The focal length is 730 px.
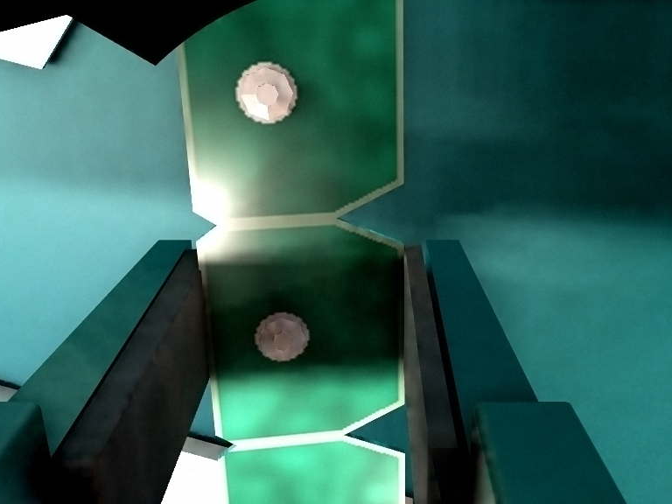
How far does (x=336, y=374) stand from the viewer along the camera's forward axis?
91mm

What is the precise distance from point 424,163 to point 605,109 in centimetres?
3.1

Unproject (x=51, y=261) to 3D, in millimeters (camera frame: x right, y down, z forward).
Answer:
(-53, 2, 140)

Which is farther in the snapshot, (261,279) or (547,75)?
(547,75)

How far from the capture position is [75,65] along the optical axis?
12.5 cm

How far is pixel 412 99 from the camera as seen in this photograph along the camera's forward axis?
0.121 m

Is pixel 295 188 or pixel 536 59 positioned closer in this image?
pixel 295 188

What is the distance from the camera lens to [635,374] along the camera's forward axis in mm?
135

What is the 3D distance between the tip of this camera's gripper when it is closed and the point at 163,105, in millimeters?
52

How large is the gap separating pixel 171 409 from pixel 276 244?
2.3 cm

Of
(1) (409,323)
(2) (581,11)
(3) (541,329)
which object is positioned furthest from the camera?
(3) (541,329)

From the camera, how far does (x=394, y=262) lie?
0.087 metres

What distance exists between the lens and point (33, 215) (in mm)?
137

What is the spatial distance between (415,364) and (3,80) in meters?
0.096

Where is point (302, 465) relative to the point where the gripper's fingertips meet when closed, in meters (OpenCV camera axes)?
(-0.001, 0.022, 0.001)

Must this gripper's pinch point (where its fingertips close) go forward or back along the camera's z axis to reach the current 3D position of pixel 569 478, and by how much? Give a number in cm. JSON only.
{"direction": "back", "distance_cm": 5.2}

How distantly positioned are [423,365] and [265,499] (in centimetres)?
4.4

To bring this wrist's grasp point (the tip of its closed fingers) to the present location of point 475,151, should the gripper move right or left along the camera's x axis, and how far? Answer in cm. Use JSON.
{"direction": "right", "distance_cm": 2.7}

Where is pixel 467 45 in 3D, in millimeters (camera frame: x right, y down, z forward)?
(21, -33, 117)

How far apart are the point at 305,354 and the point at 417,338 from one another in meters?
0.026

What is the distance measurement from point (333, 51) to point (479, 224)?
0.058 m

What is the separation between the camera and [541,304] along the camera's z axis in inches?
5.20

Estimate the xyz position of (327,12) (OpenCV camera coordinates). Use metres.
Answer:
(-0.001, -0.025, 0.077)

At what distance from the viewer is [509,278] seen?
0.429 feet

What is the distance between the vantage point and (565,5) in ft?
0.370

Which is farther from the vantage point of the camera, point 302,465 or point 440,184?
point 440,184

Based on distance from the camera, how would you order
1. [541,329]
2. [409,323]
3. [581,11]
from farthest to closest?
[541,329] → [581,11] → [409,323]
